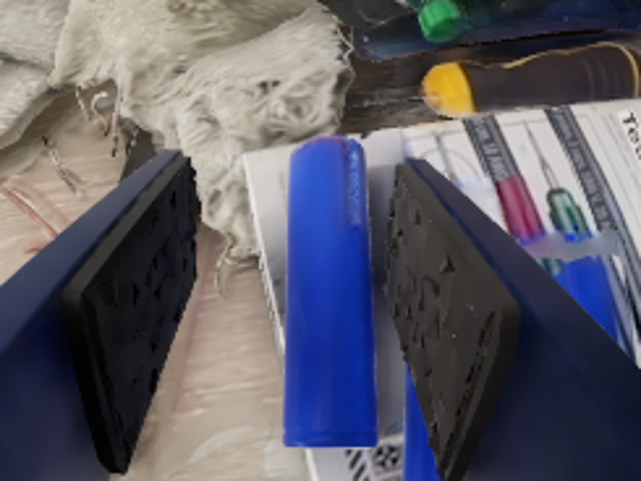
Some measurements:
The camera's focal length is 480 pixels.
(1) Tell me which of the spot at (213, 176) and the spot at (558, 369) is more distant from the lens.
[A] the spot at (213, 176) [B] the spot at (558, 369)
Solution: A
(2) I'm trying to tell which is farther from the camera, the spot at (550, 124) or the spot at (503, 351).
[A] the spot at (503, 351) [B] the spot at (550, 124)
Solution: B
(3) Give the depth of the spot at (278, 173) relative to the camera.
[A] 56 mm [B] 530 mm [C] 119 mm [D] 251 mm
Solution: C
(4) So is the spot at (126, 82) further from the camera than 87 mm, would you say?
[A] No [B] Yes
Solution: B
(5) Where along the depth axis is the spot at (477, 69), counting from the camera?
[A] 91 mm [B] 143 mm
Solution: B
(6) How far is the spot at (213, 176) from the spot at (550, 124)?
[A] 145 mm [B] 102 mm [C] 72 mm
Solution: B
